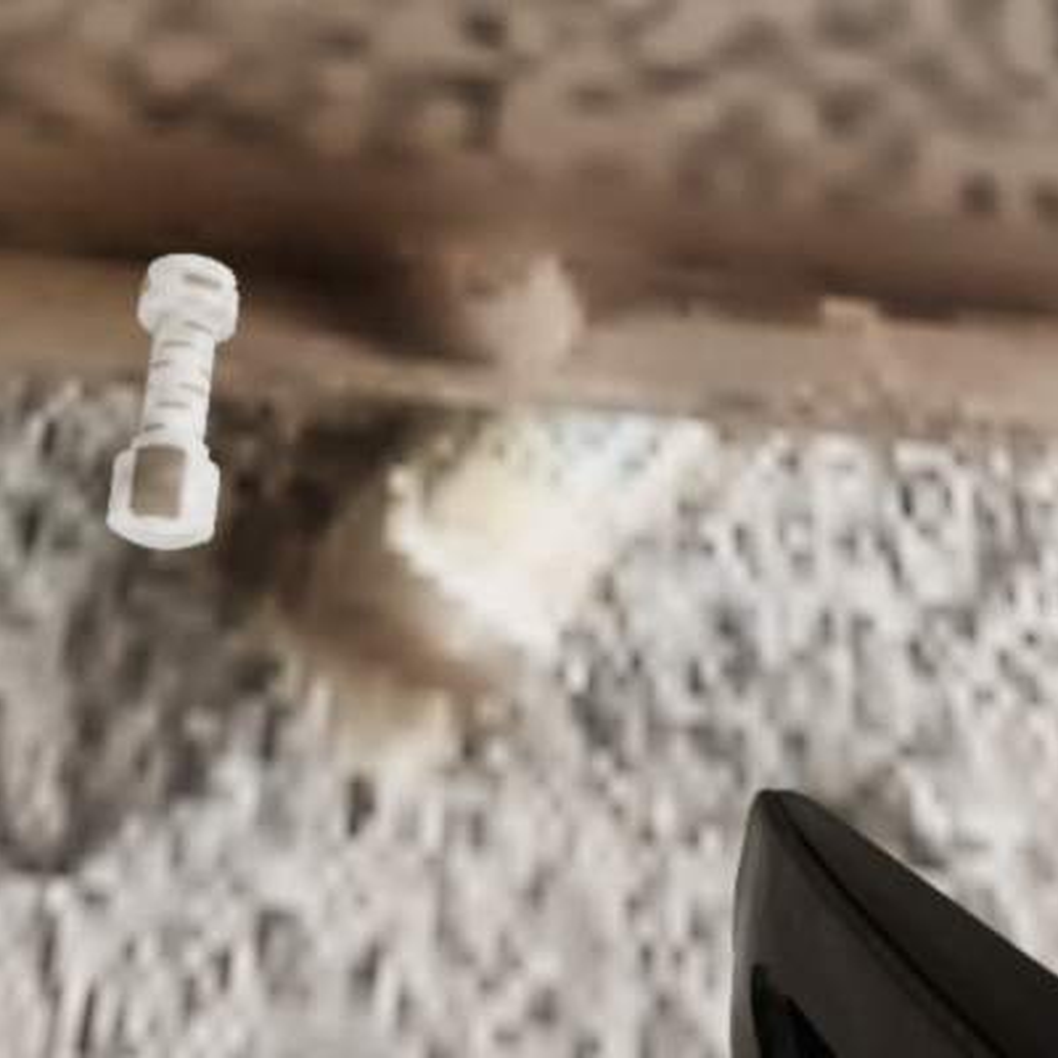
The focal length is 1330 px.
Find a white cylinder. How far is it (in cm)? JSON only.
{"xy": [157, 514], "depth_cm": 22.9}
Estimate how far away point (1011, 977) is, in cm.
7.1
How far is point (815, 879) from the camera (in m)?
0.083
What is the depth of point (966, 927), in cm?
7.7
